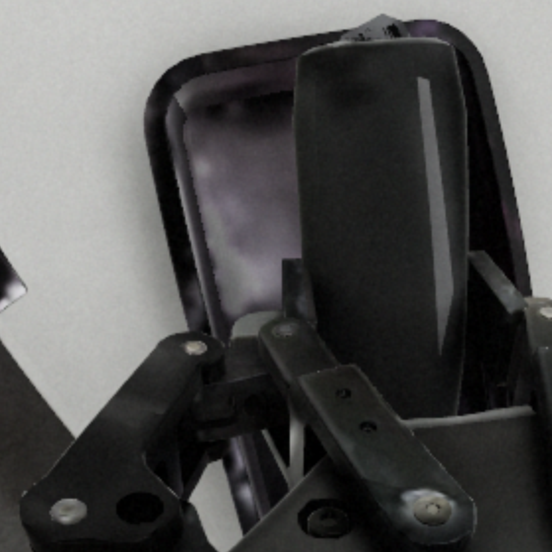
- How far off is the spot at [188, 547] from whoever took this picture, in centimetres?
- 8.0 centimetres
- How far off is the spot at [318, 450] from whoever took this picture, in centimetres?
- 10.4 centimetres
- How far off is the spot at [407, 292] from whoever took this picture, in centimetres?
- 14.6 centimetres
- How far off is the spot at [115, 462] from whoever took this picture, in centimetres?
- 8.7 centimetres
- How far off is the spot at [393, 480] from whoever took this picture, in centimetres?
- 7.9 centimetres
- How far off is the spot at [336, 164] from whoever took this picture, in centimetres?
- 14.6 centimetres
